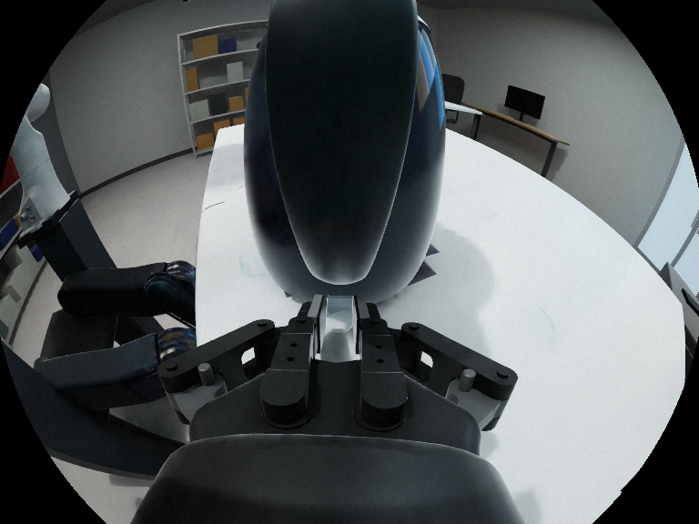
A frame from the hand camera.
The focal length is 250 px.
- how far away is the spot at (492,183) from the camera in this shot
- 39.6 cm.
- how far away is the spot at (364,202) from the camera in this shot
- 6.3 cm.
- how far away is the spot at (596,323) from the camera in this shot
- 16.5 cm.
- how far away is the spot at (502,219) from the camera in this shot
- 29.8 cm.
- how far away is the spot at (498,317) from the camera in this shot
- 18.0 cm.
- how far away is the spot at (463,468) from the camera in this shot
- 2.2 cm.
